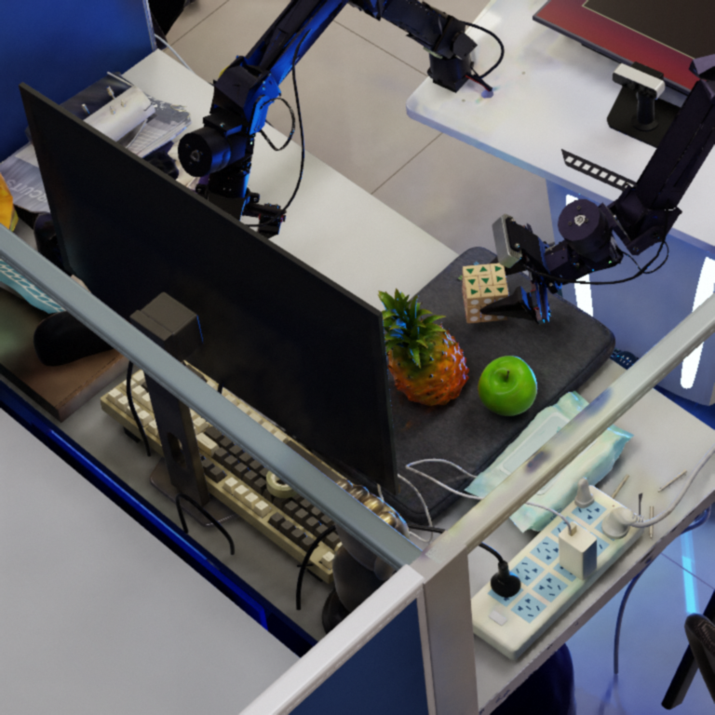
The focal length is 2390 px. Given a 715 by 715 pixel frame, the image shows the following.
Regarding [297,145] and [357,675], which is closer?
[357,675]

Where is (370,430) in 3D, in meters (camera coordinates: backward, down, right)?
(-2.949, 0.090, 0.017)

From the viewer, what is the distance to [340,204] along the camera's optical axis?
357.4cm

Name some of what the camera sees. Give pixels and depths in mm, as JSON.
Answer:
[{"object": "charger plug", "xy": [578, 552], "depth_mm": 3047}, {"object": "puzzle cube", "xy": [487, 290], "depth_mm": 3297}]

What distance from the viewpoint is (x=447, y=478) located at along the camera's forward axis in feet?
10.56

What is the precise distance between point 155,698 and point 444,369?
1.923 feet

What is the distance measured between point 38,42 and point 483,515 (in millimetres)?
1288

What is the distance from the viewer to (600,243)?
3.21m

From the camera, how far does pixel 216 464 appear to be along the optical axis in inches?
127.50

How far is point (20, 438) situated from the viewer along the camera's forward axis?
3.35 meters

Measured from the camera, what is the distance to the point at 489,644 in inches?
121.40

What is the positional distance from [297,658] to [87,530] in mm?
359

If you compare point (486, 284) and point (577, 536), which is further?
point (486, 284)

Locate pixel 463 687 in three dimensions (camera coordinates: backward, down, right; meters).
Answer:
(-2.855, 0.393, 0.126)

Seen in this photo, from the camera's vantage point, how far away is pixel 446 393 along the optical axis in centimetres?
326.7

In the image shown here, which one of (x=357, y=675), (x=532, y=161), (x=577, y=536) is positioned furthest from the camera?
(x=532, y=161)

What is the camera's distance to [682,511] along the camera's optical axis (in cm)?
318.8

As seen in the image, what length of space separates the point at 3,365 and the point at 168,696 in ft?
1.94
